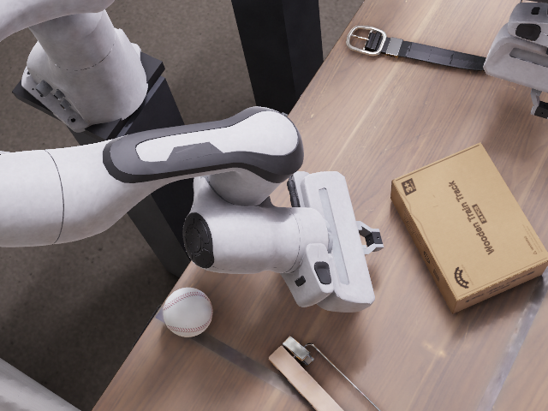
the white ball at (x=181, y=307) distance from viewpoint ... 1146 mm.
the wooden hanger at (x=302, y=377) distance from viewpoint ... 1147 mm.
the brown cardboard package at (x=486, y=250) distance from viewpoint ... 1139 mm.
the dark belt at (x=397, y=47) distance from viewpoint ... 1355 mm.
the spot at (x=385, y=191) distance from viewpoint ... 1265 mm.
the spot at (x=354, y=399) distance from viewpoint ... 1143 mm.
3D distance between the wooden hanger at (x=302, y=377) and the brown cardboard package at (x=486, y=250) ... 316 mm.
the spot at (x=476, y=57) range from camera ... 1337 mm.
